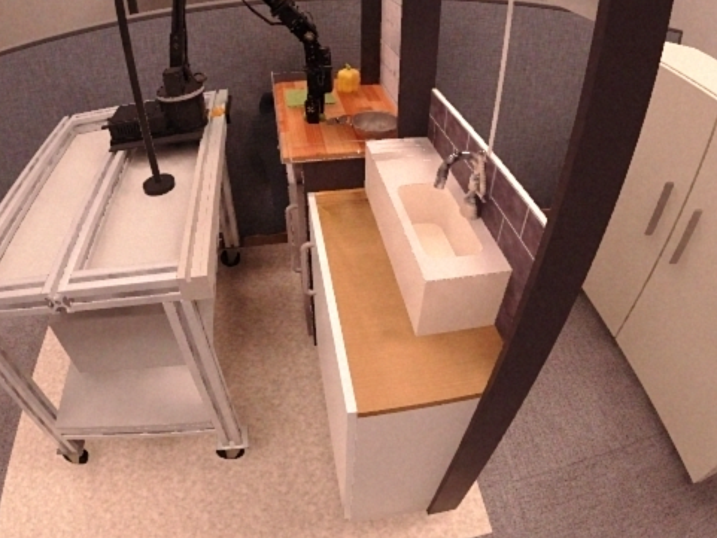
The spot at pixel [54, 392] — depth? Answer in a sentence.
That's 0.972 m.
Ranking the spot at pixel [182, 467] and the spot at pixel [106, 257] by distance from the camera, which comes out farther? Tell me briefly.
The spot at pixel [182, 467], I'd say.
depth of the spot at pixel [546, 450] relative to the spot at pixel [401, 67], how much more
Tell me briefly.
0.220 m behind.
